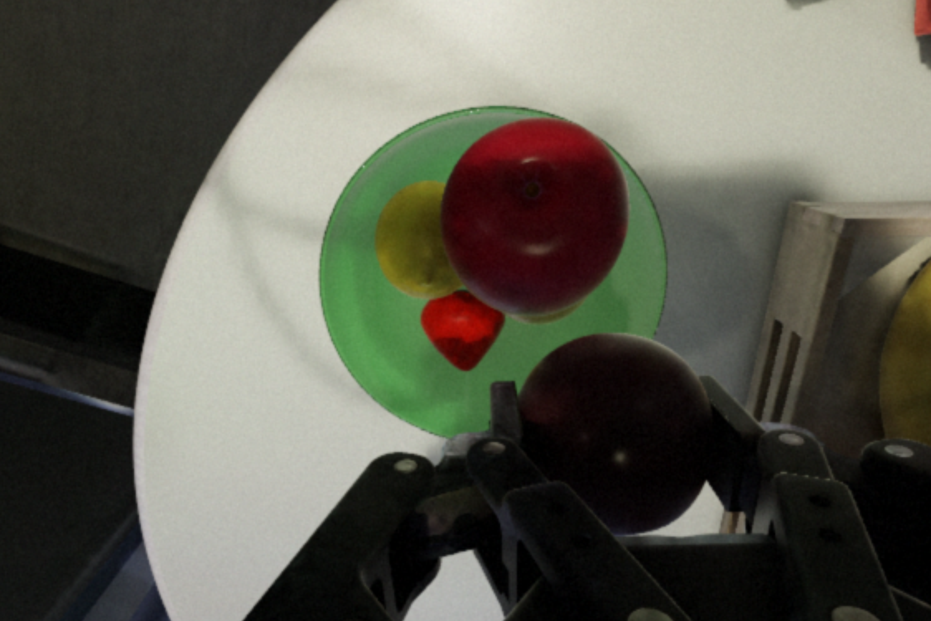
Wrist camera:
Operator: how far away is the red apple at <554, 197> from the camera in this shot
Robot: 20.9 cm
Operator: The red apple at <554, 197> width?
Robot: 7.0 cm
